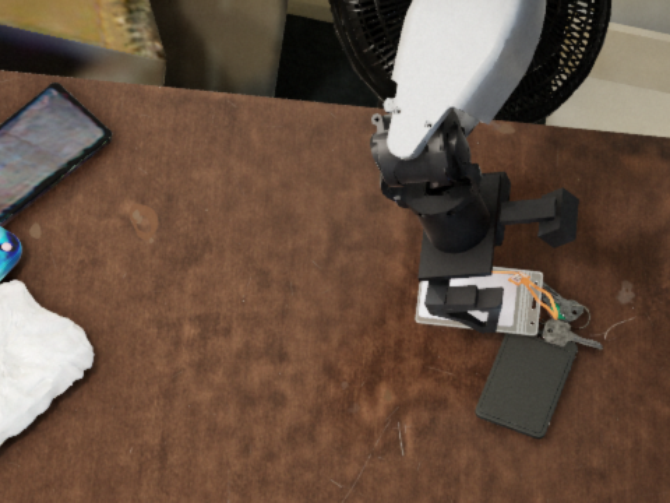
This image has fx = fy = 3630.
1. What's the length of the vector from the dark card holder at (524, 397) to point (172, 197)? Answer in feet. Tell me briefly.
The Euclidean distance from the dark card holder at (524, 397) to point (172, 197) measures 1.2 ft.
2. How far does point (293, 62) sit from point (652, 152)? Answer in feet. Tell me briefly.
Measured point to point, point (652, 152) and point (293, 62) are 3.2 ft apart.
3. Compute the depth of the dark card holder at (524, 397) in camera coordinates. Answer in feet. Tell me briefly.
The camera is separated from the dark card holder at (524, 397) by 10.4 ft.
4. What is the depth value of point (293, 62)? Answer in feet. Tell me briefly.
The distance from the camera to point (293, 62) is 14.0 ft.
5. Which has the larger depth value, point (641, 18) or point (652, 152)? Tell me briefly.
Between point (641, 18) and point (652, 152), the more distant from the lens is point (641, 18).
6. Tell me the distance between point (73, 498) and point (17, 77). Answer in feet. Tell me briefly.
Between point (73, 498) and point (17, 77), the distance is 1.4 ft.
